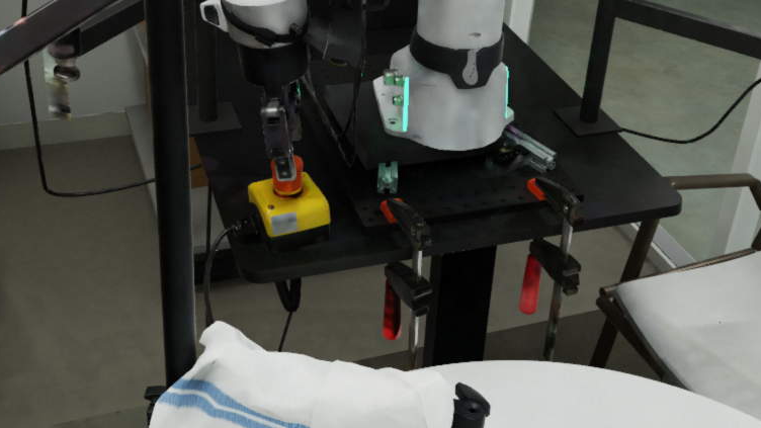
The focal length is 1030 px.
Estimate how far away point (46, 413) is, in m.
2.073
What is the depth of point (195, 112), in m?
1.479
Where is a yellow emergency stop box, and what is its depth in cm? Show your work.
Location: (294, 218)
Edges: (231, 225), (328, 203)
Size in the image = sqrt((328 - 231)^2 + (225 - 203)^2) = 99 px
Actual size ≈ 11.7 cm
Distance from the camera = focal length * actual size / size in the image = 1030 * 11.7 / 99 = 121.7 cm
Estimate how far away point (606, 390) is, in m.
1.258
